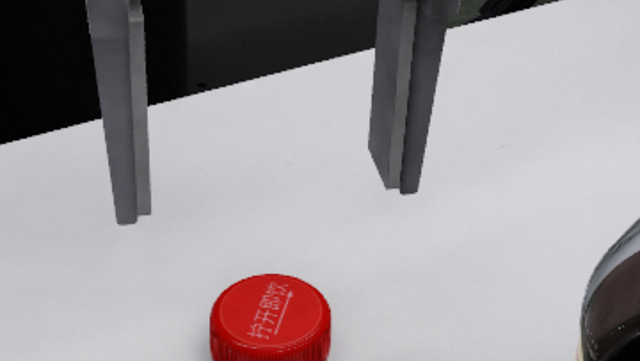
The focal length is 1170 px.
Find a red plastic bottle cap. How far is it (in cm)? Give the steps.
Pixel: (267, 317)
Opposite edges: (210, 332), (330, 332)
Size in the image = 330 - 210 = 120 px
Physical size ≈ 2.9 cm
Distance from the camera = focal length × physical size / size in the image = 1170 × 2.9 / 120 = 28.3 cm
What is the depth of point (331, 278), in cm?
31.5
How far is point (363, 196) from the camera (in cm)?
34.6
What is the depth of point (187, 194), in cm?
34.0
